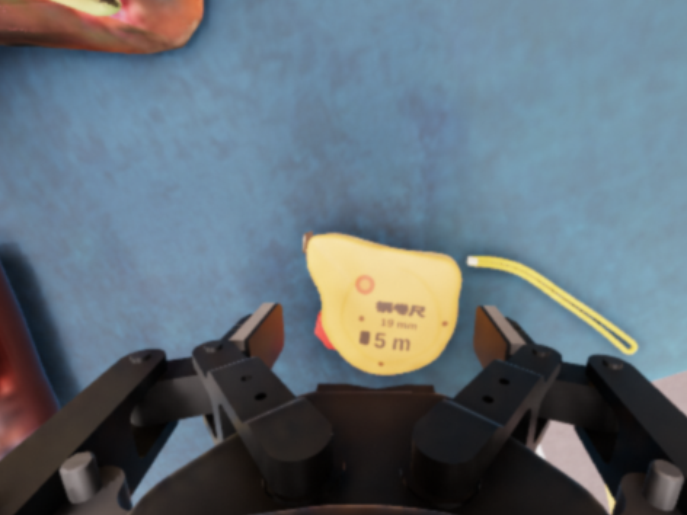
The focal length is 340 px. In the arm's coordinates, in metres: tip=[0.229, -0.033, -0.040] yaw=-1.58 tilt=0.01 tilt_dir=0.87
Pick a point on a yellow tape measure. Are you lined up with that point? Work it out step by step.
Yellow tape measure: pixel (371, 293)
Spot straight below the gripper: (379, 315)
Error right in the picture ≈ -0.003 m
Error up in the picture ≈ 0.011 m
Picture right, in the arm's axes = (cos(yaw), sin(yaw)) = (cos(-1.58), sin(-1.58)) = (-0.009, -1.000)
Picture up, in the arm's axes = (-sin(yaw), cos(yaw)) = (1.000, -0.009)
Move = error right · picture right + error up · picture up = -0.003 · (-0.009, -1.000) + 0.011 · (1.000, -0.009) = (0.011, 0.003) m
New position = tip + move = (0.229, -0.033) + (0.011, 0.003) = (0.240, -0.030) m
Length of the move = √(0.011² + 0.003²) = 0.011 m
Lined up (within 0.02 m)? 0.011 < 0.02, so yes
